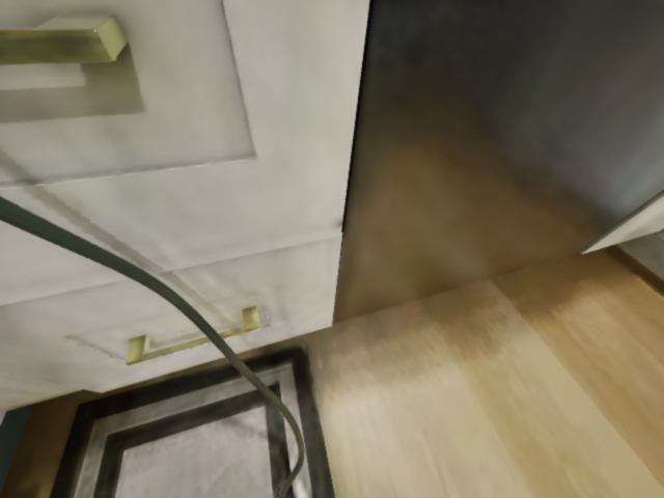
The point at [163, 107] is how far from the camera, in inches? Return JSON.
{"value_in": 4.9}
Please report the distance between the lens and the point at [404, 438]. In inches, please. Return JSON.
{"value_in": 18.5}
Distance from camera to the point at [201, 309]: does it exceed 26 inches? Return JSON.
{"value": false}
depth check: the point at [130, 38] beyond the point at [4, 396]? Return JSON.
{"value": false}
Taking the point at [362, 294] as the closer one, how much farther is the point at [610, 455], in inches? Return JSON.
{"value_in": 3.2}
